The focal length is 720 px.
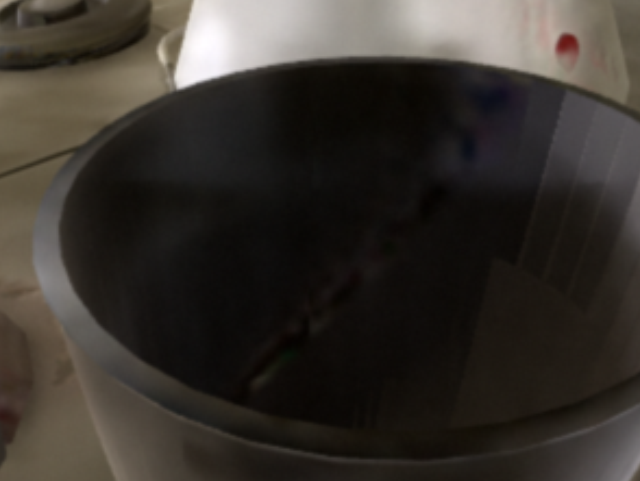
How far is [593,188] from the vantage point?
8.2 centimetres

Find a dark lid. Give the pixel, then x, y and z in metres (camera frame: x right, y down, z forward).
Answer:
(20,33), at (-0.181, -0.119, 0.390)

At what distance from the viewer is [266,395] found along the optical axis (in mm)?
110

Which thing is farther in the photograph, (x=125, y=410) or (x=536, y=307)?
(x=536, y=307)

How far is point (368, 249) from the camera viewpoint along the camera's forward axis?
102 millimetres

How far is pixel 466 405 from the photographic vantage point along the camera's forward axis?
0.355 feet

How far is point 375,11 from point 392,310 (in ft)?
0.42

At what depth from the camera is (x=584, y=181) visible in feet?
0.27

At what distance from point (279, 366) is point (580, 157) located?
5.4 centimetres

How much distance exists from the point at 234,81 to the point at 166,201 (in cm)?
1.6

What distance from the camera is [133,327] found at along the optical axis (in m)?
0.08

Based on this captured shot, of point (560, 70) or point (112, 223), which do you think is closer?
point (112, 223)

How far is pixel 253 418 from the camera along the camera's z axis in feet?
0.13

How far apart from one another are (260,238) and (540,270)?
0.124ft

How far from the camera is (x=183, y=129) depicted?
0.08 metres

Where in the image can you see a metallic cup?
[294,477]

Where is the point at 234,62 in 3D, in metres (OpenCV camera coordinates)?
(-0.032, -0.065, 0.254)

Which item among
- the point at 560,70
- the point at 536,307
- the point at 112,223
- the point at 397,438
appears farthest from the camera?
the point at 560,70

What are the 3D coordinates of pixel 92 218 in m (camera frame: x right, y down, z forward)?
(-0.022, -0.002, 0.068)
